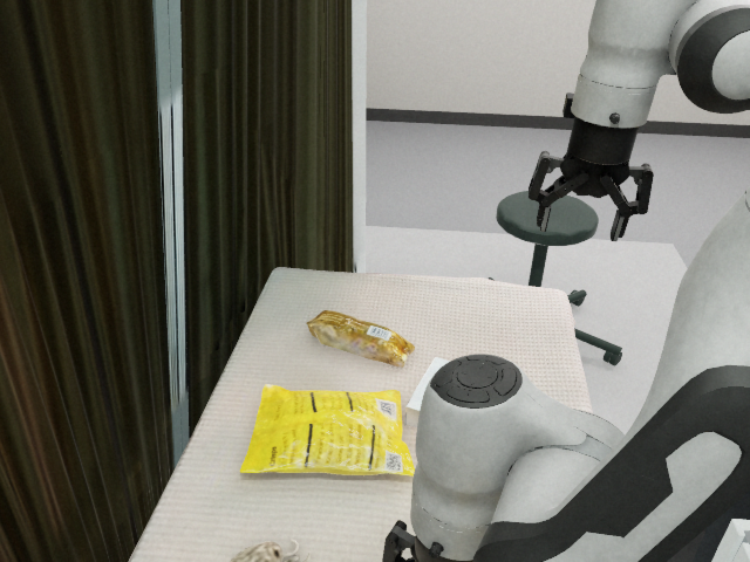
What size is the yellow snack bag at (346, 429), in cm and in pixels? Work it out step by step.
True size ≈ 21.4 cm
Edges: (254, 428), (401, 431)
Size in the image = √((401 − 254)² + (431 − 428)²) = 147 px
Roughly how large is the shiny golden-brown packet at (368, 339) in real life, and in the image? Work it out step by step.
True size ≈ 19.1 cm
Edges: (308, 320), (410, 353)
Size in the image = √((410 − 308)² + (353 − 320)²) = 107 px
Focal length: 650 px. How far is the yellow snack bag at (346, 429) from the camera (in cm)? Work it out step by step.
Distance = focal length × true size / size in the image = 650 × 21.4 / 147 = 94.6 cm
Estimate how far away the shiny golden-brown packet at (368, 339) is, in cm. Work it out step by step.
Distance = focal length × true size / size in the image = 650 × 19.1 / 107 = 116.0 cm
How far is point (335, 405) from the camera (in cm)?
94.7
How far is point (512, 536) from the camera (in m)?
0.43
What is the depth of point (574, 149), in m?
0.79
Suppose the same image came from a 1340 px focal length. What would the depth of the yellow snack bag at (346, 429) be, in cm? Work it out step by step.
Distance = focal length × true size / size in the image = 1340 × 21.4 / 147 = 195.1 cm
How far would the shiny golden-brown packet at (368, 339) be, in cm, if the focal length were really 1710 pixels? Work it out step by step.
Distance = focal length × true size / size in the image = 1710 × 19.1 / 107 = 305.2 cm
